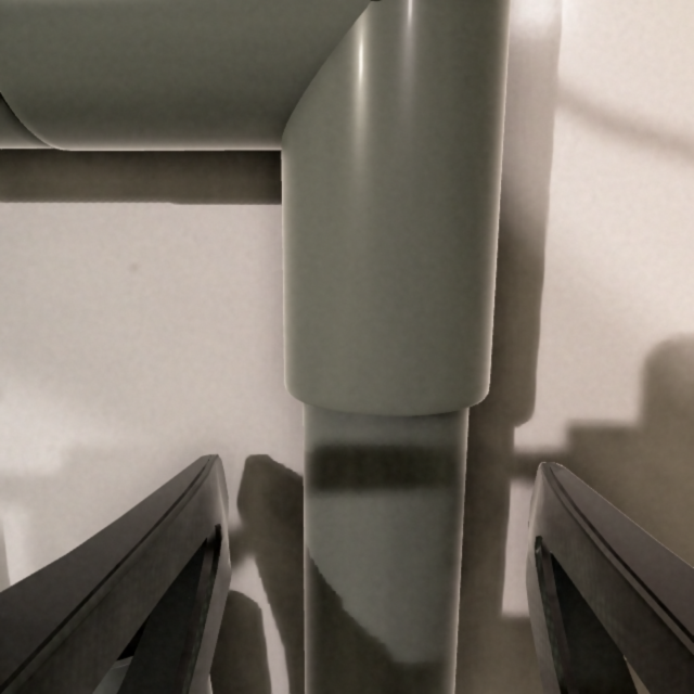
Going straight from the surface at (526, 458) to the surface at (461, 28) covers 7 centimetres.
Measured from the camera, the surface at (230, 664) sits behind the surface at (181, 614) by 3 centimetres.
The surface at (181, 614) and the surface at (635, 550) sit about 7 centimetres from each other.
